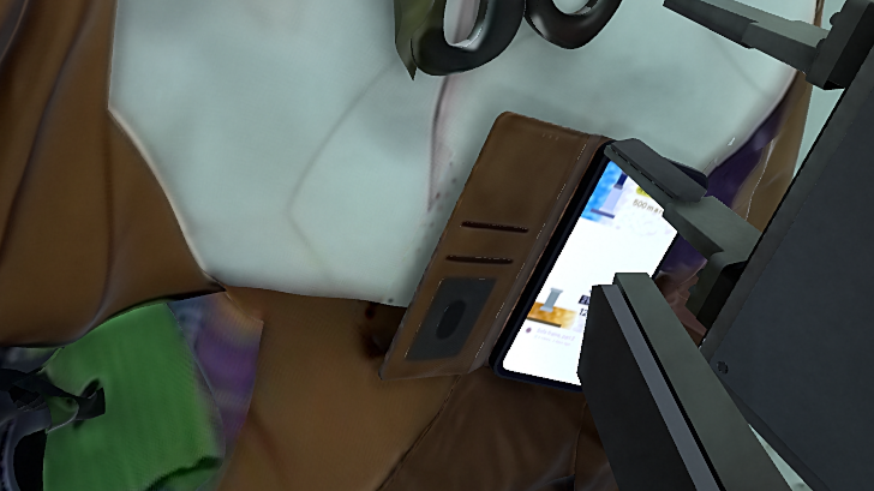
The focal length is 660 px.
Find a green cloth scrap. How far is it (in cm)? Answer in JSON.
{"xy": [148, 436], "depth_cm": 30.7}
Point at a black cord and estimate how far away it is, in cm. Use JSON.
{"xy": [30, 485], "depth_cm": 27.4}
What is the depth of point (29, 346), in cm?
25.1
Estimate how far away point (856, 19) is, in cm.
18.1
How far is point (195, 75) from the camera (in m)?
0.285
